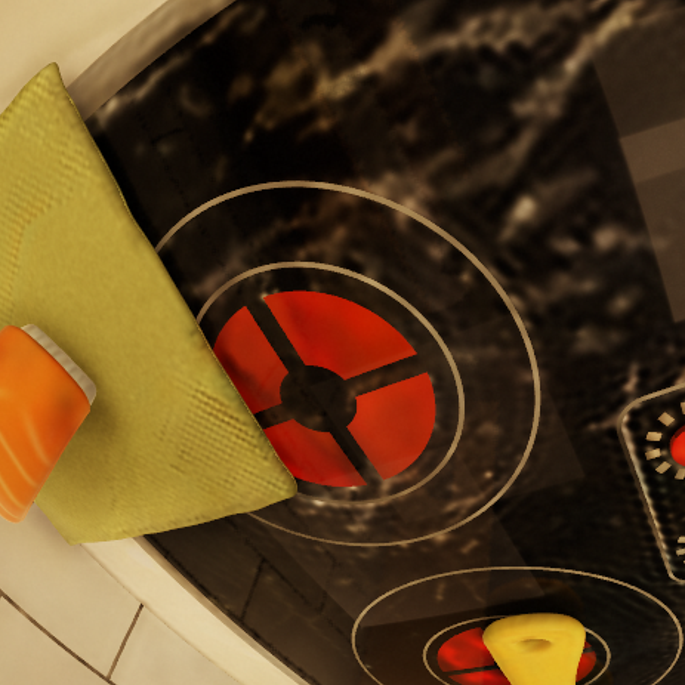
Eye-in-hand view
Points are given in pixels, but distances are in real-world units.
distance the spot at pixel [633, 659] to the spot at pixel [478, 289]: 137 millimeters
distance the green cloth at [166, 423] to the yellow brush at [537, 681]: 130 millimeters
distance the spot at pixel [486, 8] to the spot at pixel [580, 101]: 21 millimeters
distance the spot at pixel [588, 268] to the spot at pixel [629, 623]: 112 millimeters
